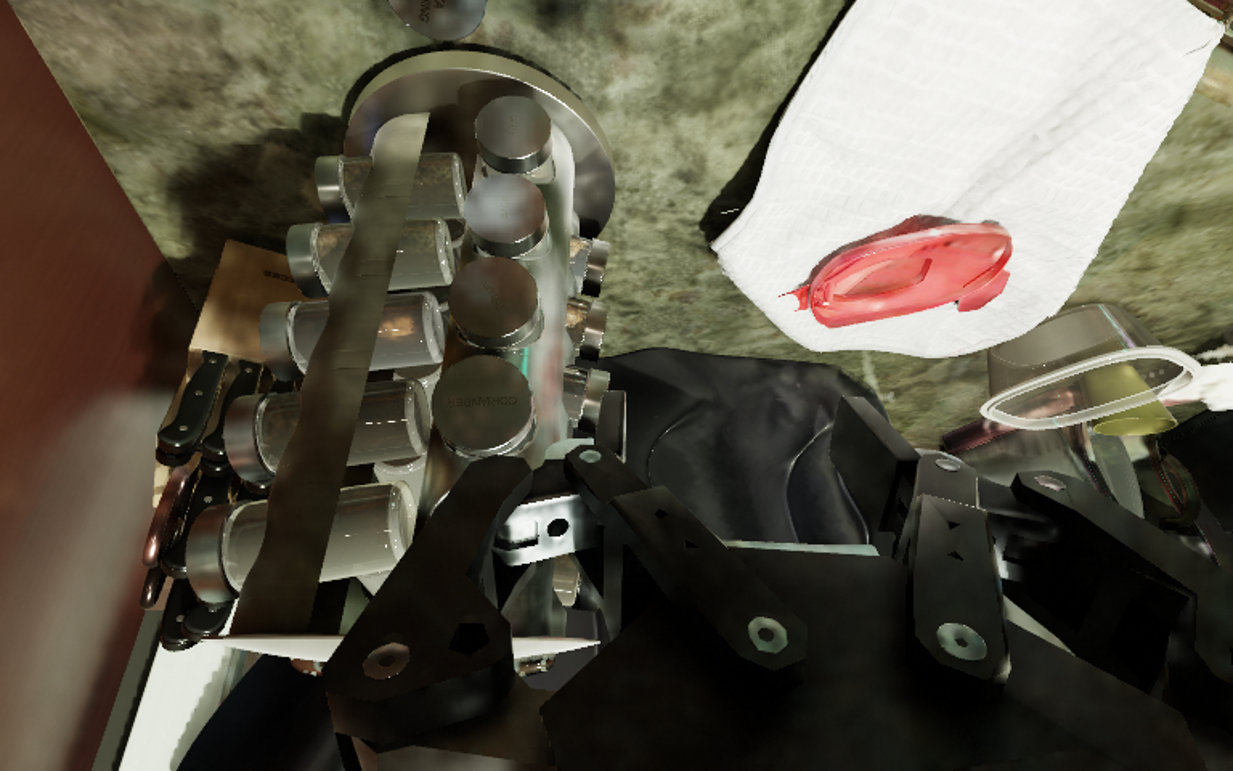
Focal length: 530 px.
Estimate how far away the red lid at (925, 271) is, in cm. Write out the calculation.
Actual size ≈ 19.5 cm
Edges: (794, 289), (1008, 261)
Apparent size = √((1008 - 794)² + (289 - 261)²) = 216 px
Depth = focal length × actual size / apparent size = 530 × 19.5 / 216 = 47.8 cm
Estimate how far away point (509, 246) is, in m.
0.281
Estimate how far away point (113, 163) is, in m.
0.402
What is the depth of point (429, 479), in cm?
24.5
